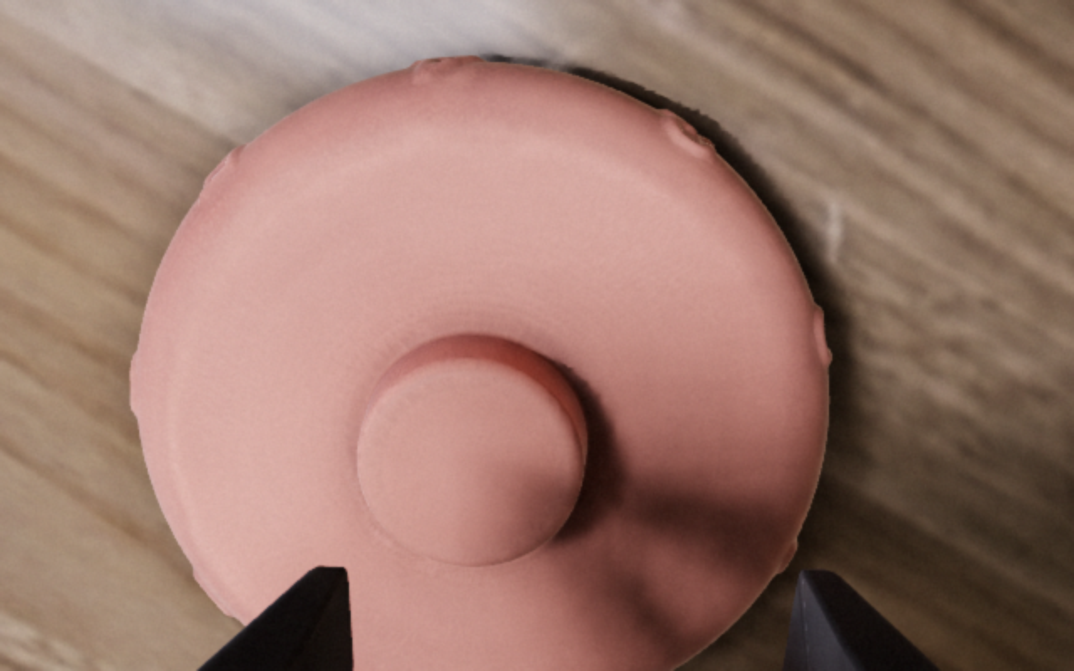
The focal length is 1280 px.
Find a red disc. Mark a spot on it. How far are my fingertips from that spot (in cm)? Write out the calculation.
Where the fingertips would meet: pixel (567, 624), depth ≈ 11.4 cm
Red disc: pixel (576, 413), depth ≈ 14.6 cm
Ahead = object depth − fingertip depth = 14.6 − 11.4 = 3.2 cm
Right of the fingertips ≈ 0.2 cm
Down from the fingertips ≈ -1.7 cm
Straight-line distance = √(ahead² + right² + down²) = √(3.2² + 0.2² + (-1.7)²) = 3.6 cm
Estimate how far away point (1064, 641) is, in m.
0.177
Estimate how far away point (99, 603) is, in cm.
18.1
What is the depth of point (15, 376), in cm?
17.1
